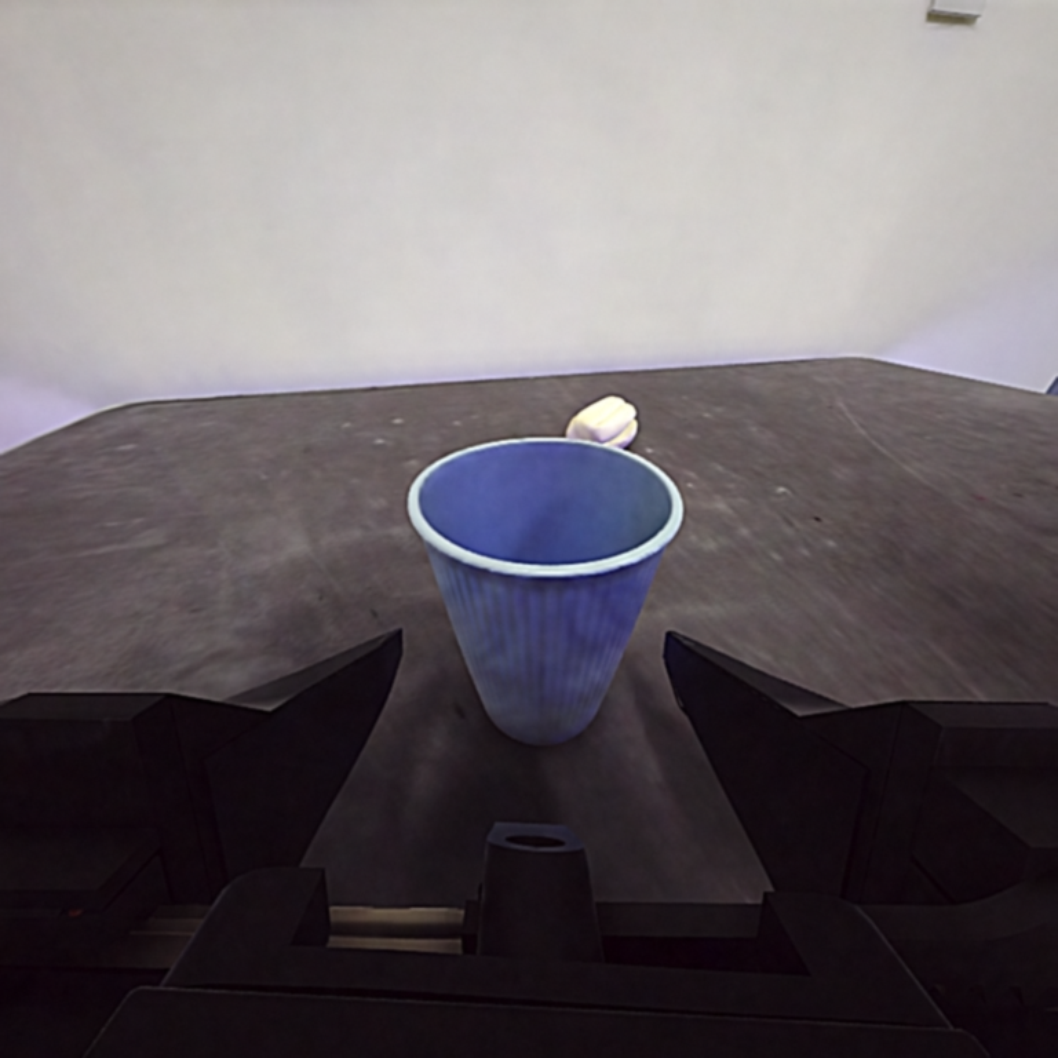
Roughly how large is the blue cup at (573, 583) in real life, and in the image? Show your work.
Physical size ≈ 9.7 cm
Edges: (519, 439), (611, 681)
Size in pixels = √((611 - 519)² + (681 - 439)²) = 259 px
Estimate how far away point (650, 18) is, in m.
0.49
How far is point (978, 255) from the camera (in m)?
0.75
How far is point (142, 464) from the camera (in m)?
0.39
